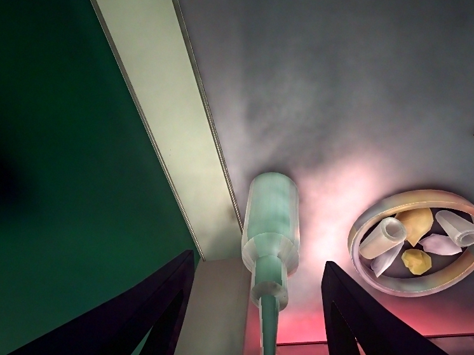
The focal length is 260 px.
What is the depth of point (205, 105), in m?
0.143
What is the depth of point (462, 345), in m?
0.216
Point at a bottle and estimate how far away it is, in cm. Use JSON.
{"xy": [270, 212], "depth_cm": 11.8}
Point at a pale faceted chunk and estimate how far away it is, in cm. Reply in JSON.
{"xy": [446, 242], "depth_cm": 17.2}
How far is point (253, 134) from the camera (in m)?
0.151
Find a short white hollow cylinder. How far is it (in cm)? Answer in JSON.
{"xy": [387, 228], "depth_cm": 16.0}
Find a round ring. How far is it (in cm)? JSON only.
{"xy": [410, 198], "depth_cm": 15.5}
